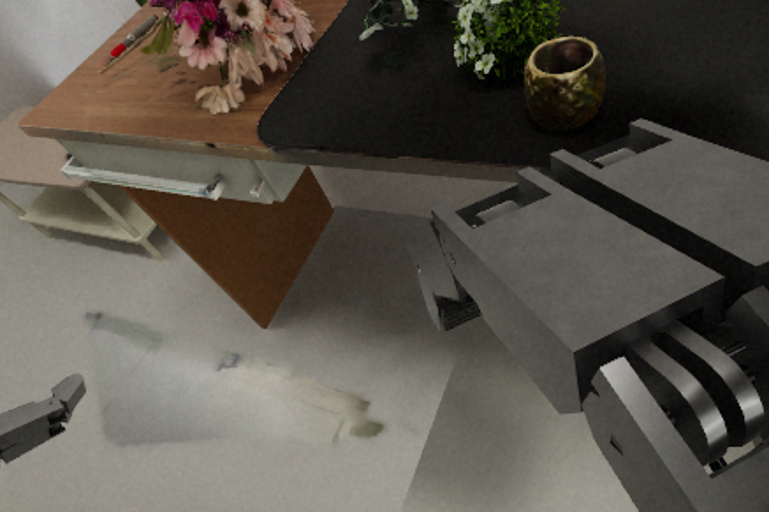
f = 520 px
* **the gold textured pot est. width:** 74mm
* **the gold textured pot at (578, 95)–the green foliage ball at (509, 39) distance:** 121mm
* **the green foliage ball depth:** 546mm
